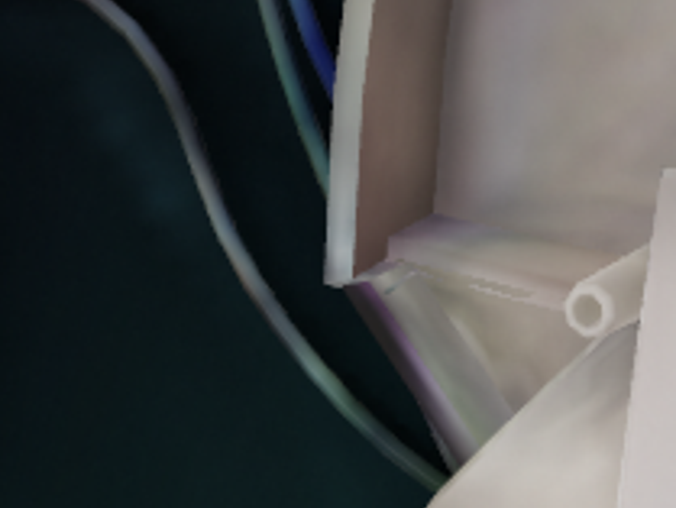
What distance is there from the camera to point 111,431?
572mm

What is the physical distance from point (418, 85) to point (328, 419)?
0.106 feet

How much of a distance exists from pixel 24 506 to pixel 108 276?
0.019 metres

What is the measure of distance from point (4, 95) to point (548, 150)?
5.4 cm

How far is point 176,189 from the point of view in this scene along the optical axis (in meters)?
0.576

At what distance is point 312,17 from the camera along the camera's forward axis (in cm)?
57.3

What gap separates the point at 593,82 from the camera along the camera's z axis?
0.548m

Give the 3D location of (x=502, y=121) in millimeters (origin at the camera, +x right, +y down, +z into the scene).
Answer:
(12, -10, 550)

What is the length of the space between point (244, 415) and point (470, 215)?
28 mm

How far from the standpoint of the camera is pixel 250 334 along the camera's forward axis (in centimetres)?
57.0

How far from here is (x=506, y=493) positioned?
0.519 m

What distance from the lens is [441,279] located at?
54.3 cm

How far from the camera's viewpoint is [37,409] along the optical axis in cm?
57.4

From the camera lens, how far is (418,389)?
0.536 meters

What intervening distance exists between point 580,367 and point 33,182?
75 mm

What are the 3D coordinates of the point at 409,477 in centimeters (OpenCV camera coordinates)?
(0.5, 1.7, 56.2)

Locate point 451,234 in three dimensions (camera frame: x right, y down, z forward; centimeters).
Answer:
(0.8, -0.1, 54.8)

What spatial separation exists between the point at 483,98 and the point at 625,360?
3.9 centimetres
